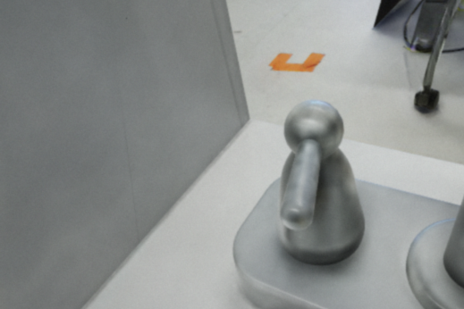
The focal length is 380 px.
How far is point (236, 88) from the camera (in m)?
0.195
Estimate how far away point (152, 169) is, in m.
0.154
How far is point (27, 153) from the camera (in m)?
0.107
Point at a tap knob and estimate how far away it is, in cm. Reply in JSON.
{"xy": [312, 187], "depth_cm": 8.6}
